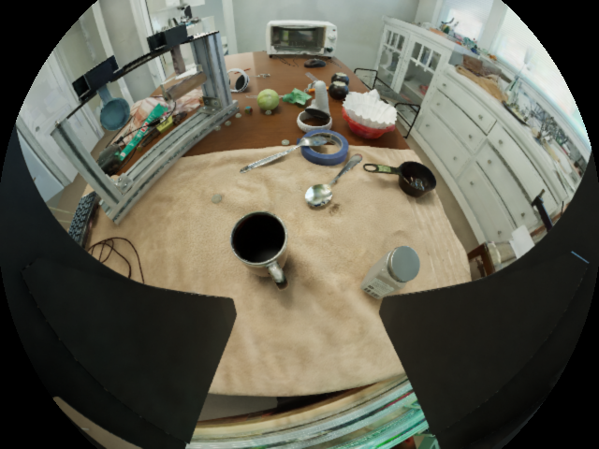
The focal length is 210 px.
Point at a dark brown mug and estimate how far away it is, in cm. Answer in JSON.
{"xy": [260, 248], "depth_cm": 33.0}
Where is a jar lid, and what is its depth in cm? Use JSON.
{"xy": [408, 266], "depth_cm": 21.5}
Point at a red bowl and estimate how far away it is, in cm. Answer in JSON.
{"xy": [357, 126], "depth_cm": 46.2}
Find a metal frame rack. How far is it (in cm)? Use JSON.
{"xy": [147, 166], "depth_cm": 39.0}
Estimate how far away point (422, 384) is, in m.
0.049
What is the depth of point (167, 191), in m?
0.393
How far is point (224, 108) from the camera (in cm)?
49.6
